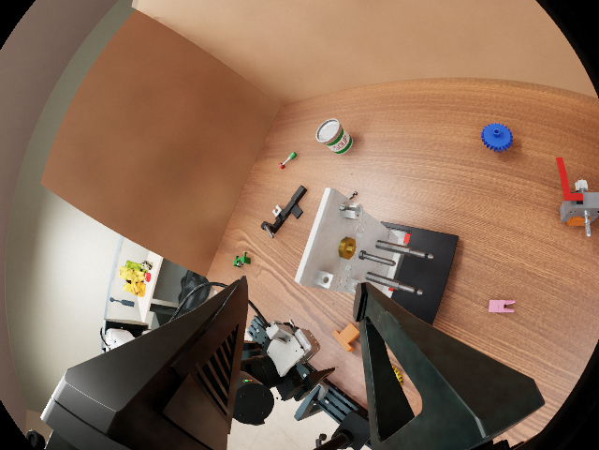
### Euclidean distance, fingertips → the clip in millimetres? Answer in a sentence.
The gap between the jaw tips and the clip is about 363 millimeters.

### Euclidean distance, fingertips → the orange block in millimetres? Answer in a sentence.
The gap between the jaw tips and the orange block is about 385 millimeters.

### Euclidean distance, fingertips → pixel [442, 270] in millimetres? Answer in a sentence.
The gap between the jaw tips and pixel [442, 270] is about 341 millimeters.

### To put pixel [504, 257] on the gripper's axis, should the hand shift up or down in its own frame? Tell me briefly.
You'd move down.

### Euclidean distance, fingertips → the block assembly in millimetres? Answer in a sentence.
The gap between the jaw tips and the block assembly is about 413 millimeters.

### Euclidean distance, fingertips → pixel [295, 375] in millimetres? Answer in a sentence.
The gap between the jaw tips and pixel [295, 375] is about 297 millimeters.

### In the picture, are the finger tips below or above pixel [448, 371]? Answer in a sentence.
The finger tips appear above pixel [448, 371] in the picture.

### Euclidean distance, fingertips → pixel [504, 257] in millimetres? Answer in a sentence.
The gap between the jaw tips and pixel [504, 257] is about 383 millimeters.

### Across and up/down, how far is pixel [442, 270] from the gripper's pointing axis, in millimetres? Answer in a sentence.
It's 229 millimeters to the right and 151 millimeters down in the gripper's frame.

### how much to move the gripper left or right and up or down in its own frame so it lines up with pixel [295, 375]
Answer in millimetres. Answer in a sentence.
Move the gripper 10 millimeters to the left and 278 millimeters down.

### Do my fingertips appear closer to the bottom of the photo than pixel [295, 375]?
No.

